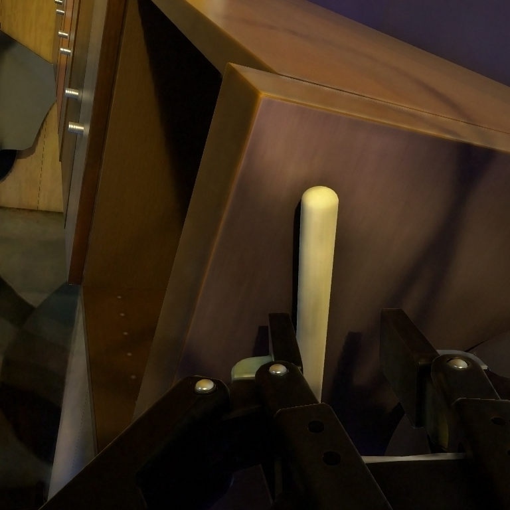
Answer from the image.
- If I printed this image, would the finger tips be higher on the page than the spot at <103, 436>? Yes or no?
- Yes.
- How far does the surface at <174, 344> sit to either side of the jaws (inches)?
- 2.3 inches left, roughly.
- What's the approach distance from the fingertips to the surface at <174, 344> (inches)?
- That'd be 0.7 inches.
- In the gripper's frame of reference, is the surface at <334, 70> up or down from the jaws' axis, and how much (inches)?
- Go 3.6 inches up.
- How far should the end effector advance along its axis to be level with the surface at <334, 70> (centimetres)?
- Roughly 7.8 centimetres ahead of the tips.
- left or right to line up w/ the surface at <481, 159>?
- Right, I think.
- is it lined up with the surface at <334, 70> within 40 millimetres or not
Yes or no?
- no
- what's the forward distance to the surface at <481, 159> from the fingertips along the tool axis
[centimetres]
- Roughly 1.9 centimetres ahead of the tips.
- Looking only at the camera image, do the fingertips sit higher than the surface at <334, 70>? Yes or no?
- No.
